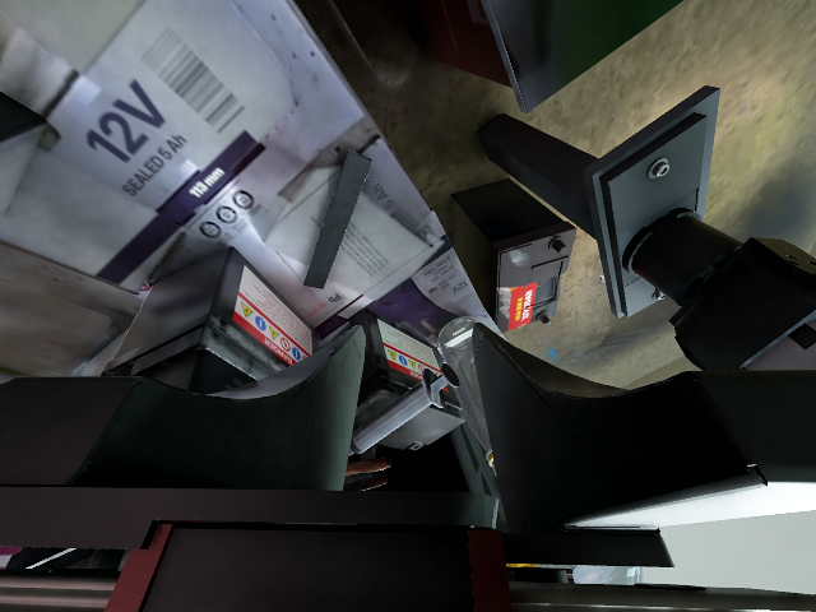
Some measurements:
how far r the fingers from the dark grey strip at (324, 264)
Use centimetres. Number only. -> 12.5
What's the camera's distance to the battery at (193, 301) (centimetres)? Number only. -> 18.6
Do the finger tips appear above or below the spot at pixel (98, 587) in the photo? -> above
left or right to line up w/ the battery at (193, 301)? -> left
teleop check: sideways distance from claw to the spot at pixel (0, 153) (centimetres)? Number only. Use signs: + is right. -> -18.0
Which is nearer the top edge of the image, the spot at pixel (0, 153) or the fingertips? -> the spot at pixel (0, 153)
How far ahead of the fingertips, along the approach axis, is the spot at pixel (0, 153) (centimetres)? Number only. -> 4.8
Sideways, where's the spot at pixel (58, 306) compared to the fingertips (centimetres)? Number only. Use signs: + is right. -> -24.6
